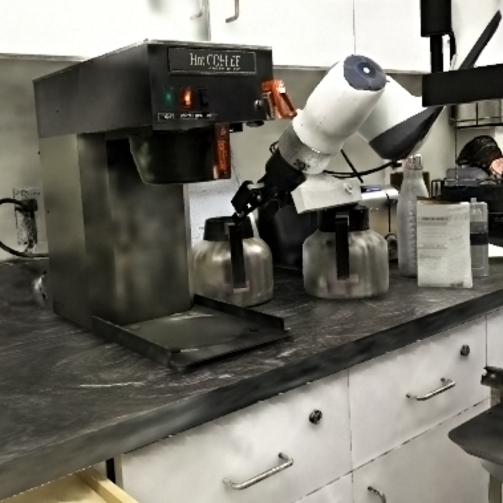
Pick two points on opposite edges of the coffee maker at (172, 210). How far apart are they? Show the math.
Real size: about 44.8 cm
Edges: (160, 38), (184, 371)
Apparent size = sqrt((184 - 160)^2 + (371 - 38)^2) = 334 px
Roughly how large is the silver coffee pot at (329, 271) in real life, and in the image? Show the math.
Real size: about 16.7 cm
Edges: (345, 211), (345, 299)
Apparent size = 299 - 211 = 88 px
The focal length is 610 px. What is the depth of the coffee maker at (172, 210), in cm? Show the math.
Depth = focal length * real size / apparent size = 610 * 44.8 / 334 = 81.8 cm
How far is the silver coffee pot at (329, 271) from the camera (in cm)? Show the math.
Depth = focal length * real size / apparent size = 610 * 16.7 / 88 = 115.8 cm
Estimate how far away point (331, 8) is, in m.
1.273
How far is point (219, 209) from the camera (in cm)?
144.5
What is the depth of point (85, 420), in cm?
69.8
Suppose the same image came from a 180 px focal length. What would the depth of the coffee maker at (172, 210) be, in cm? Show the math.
Depth = focal length * real size / apparent size = 180 * 44.8 / 334 = 24.1 cm
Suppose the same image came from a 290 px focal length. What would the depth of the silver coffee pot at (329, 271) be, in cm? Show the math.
Depth = focal length * real size / apparent size = 290 * 16.7 / 88 = 55.0 cm
